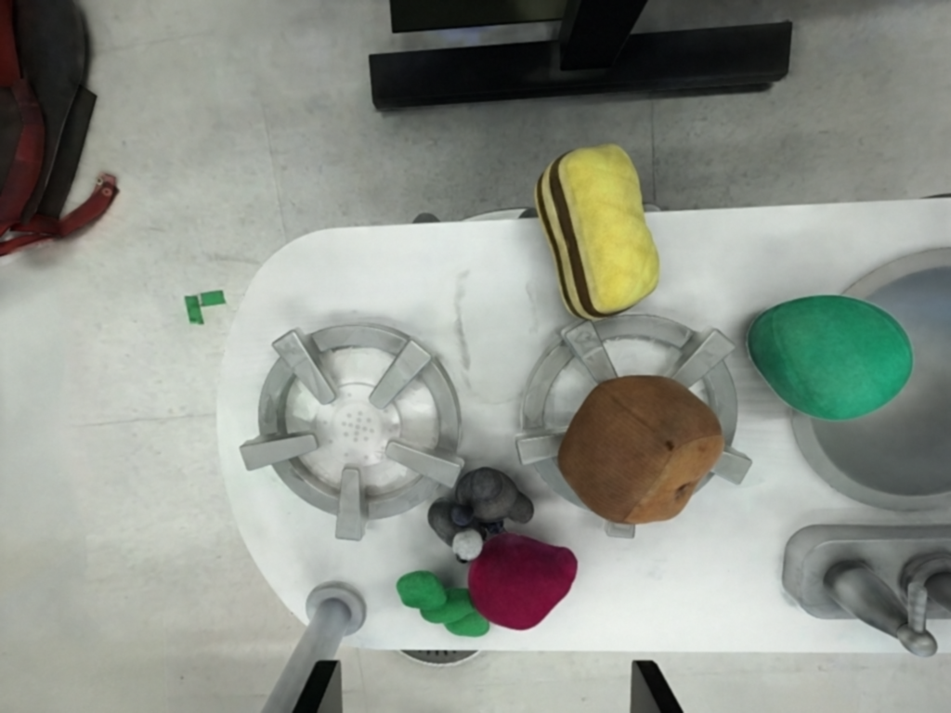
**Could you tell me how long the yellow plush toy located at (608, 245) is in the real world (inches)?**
3.3

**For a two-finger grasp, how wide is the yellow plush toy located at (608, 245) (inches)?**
1.9

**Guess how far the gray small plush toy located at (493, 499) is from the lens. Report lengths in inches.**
9.9

